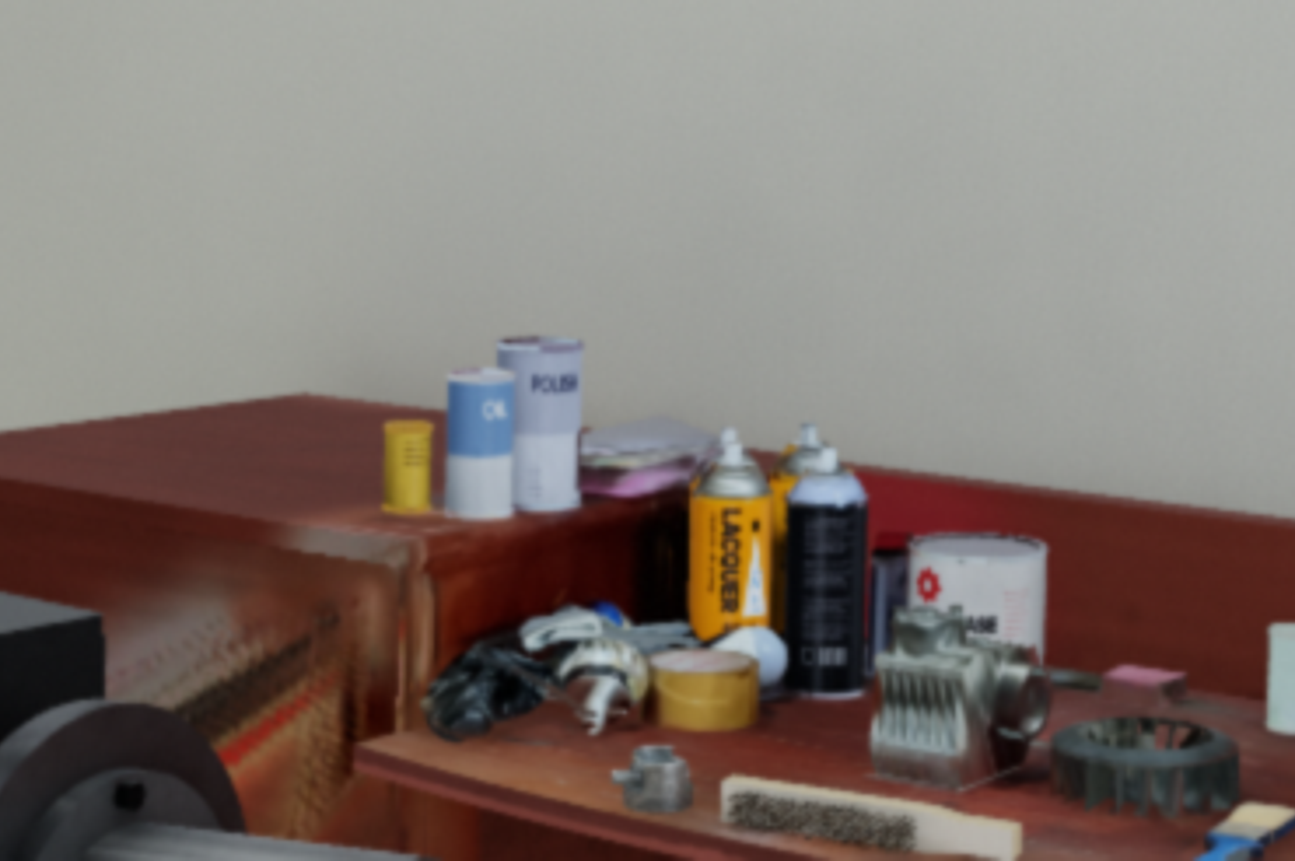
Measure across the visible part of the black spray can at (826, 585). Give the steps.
True size ≈ 20.5 cm
Edges: (826, 448), (826, 699)
Size in the image = 699 - 448 = 251 px
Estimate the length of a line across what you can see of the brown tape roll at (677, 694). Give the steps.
True size ≈ 8.7 cm
Edges: (647, 689), (758, 689)
Size in the image = 758 - 647 = 111 px
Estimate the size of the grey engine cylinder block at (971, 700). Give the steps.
True size ≈ 13.5 cm
Edges: (875, 693), (1049, 707)
Size in the image = sqrt((1049 - 875)^2 + (707 - 693)^2) = 175 px
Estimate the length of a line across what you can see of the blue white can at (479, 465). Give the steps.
True size ≈ 9.2 cm
Edges: (479, 403), (479, 517)
Size in the image = 517 - 403 = 114 px
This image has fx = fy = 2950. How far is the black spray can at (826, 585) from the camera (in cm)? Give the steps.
Depth = focal length * true size / size in the image = 2950 * 20.5 / 251 = 240.9 cm
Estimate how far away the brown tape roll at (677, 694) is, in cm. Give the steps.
Depth = focal length * true size / size in the image = 2950 * 8.7 / 111 = 231.2 cm
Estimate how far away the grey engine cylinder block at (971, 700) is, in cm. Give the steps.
Depth = focal length * true size / size in the image = 2950 * 13.5 / 175 = 227.6 cm
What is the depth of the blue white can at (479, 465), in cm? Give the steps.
Depth = focal length * true size / size in the image = 2950 * 9.2 / 114 = 238.1 cm
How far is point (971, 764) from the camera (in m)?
2.144
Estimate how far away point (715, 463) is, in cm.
246.4
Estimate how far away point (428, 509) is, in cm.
239.8
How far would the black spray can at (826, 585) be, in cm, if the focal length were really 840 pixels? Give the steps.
Depth = focal length * true size / size in the image = 840 * 20.5 / 251 = 68.6 cm
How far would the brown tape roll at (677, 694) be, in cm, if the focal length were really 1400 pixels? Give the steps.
Depth = focal length * true size / size in the image = 1400 * 8.7 / 111 = 109.7 cm
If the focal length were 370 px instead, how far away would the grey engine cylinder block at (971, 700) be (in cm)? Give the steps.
Depth = focal length * true size / size in the image = 370 * 13.5 / 175 = 28.5 cm
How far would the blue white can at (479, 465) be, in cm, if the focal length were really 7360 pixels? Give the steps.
Depth = focal length * true size / size in the image = 7360 * 9.2 / 114 = 594.0 cm
